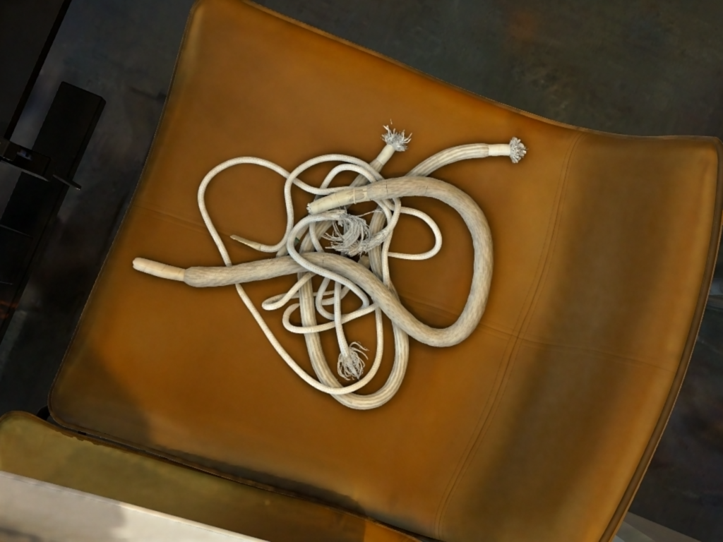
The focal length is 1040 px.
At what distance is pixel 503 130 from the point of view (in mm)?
1030

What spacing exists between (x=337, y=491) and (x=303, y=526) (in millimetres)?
46

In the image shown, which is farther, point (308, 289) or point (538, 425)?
point (308, 289)

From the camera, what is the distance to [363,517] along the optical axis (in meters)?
1.005

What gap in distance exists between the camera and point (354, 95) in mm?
1031

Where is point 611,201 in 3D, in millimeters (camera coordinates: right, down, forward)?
(219, -61, 909)

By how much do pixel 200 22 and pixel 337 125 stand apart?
6.69 inches

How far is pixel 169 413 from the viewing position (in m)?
0.997

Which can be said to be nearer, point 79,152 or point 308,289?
point 308,289

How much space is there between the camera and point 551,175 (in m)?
1.006

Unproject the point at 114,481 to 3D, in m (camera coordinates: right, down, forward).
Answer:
(-0.237, 0.202, 0.998)

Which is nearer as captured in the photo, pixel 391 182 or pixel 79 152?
pixel 391 182

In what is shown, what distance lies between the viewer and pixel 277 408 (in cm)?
101.4

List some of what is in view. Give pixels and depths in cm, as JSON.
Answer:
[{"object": "medium white cord", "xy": [359, 224], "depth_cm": 101.6}, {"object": "thin white rope", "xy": [275, 248], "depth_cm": 104.0}, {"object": "thick cream rope", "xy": [461, 327], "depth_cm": 101.8}, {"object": "medium cream rope", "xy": [382, 397], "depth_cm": 101.7}]

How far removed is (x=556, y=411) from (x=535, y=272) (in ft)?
0.581

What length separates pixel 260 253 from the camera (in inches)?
41.07

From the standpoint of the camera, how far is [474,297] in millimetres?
1019
